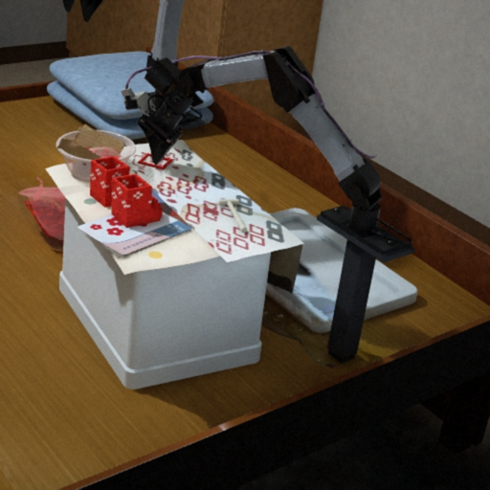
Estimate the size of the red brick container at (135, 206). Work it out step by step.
Real span ~ 11.4 cm
Edges: (129, 175), (139, 224)
Span in pixels = sqrt((139 - 129)**2 + (224 - 175)**2) = 50 px
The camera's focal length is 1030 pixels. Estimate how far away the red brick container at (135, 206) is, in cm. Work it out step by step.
Distance from the camera = focal length * real span / span in pixels = 1030 * 11.4 / 50 = 234.8 cm
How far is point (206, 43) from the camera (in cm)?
443.1
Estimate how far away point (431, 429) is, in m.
3.059
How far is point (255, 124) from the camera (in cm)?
355.0
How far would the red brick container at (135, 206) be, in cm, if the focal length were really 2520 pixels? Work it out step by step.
Distance from the camera = focal length * real span / span in pixels = 2520 * 11.4 / 50 = 574.6 cm
